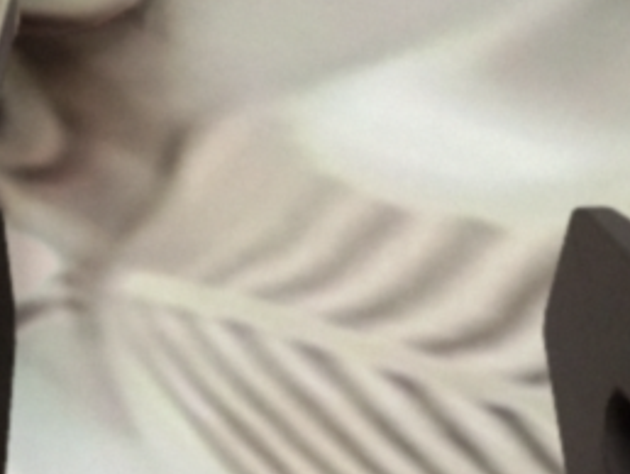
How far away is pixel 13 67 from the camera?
0.182 m

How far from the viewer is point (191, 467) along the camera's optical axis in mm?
202

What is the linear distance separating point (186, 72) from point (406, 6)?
0.036 m

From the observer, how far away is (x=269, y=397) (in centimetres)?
19.9

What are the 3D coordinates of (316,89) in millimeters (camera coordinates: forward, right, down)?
(175, 0, -22)

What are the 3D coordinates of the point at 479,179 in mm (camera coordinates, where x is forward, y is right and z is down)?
(175, 24, -9)

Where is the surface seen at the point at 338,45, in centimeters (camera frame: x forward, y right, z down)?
(17.1, 0.3, -2.8)

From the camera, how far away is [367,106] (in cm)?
17.5

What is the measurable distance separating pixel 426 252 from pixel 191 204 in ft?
0.123

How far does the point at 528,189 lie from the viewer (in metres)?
0.174

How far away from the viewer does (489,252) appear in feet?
0.588

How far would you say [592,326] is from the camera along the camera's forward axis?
92mm

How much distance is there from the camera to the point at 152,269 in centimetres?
19.3

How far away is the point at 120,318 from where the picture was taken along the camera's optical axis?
0.646 feet
